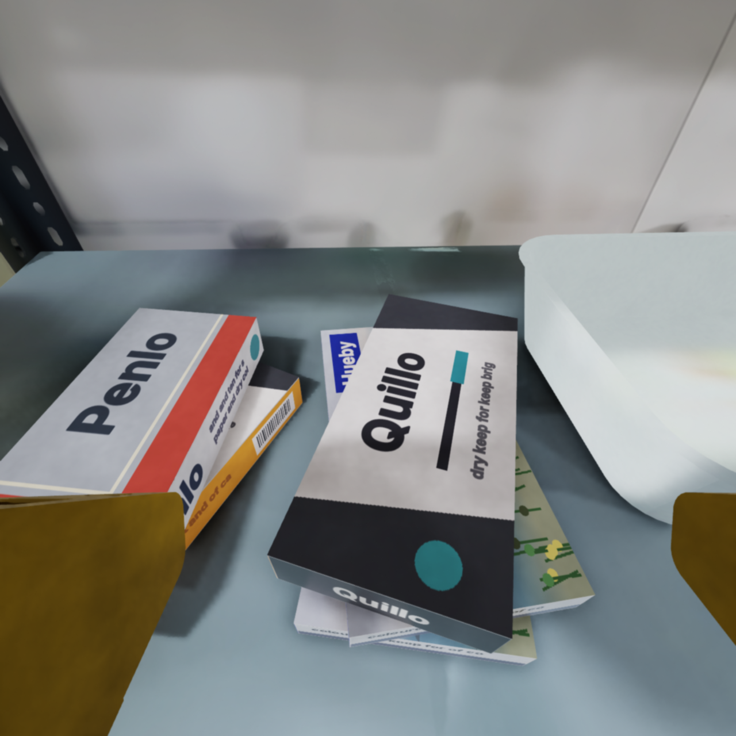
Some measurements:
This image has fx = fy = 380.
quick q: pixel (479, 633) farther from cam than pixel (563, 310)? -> no
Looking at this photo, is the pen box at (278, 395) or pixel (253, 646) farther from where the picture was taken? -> For the pen box at (278, 395) versus pixel (253, 646), the deeper object is the pen box at (278, 395).
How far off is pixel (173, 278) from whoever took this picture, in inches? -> The camera is separated from pixel (173, 278) by 12.8 inches.
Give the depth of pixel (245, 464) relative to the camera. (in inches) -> The estimated depth of pixel (245, 464) from the camera is 7.5 inches.
